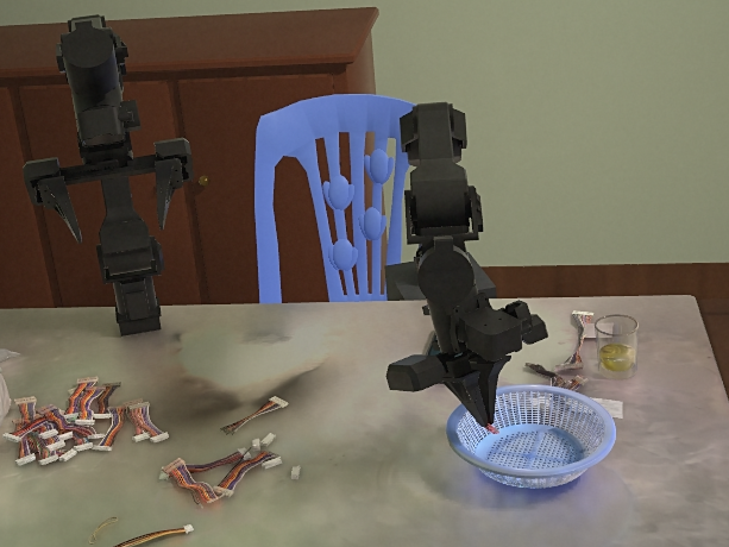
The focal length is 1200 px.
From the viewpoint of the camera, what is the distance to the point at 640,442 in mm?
1391

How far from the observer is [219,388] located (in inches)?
62.40

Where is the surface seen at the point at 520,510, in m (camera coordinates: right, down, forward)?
(0.168, 0.256, 1.291)

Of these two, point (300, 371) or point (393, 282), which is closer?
point (300, 371)

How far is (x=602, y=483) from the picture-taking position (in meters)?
1.324

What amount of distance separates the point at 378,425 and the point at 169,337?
409 millimetres

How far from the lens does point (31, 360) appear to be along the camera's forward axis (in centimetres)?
169.8

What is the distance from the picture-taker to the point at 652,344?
1.601 meters

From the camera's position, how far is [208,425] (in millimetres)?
1502

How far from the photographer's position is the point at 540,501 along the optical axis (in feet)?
4.277

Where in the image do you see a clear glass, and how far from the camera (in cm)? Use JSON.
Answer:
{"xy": [618, 351], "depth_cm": 150.1}

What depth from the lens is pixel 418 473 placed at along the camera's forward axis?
1.369 metres

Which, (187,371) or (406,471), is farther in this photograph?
(187,371)

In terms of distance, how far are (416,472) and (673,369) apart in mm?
390

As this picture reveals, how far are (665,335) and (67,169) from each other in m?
0.815

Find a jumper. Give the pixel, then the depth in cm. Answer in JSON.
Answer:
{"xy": [76, 427], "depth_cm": 150.5}

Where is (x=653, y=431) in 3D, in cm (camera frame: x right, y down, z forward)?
(34.1, 18.6, 141.1)

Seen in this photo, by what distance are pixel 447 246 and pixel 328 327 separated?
1.779ft

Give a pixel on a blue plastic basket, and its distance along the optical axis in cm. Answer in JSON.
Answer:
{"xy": [501, 472], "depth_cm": 128.3}

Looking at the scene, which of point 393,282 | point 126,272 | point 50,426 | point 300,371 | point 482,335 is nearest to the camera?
point 482,335
